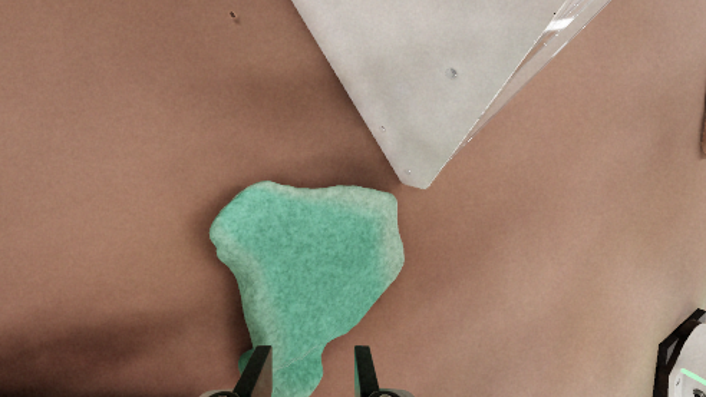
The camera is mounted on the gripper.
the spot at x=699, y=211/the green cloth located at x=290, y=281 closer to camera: The green cloth located at x=290, y=281
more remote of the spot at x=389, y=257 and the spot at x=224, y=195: The spot at x=389, y=257
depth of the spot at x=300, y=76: 0.243 meters
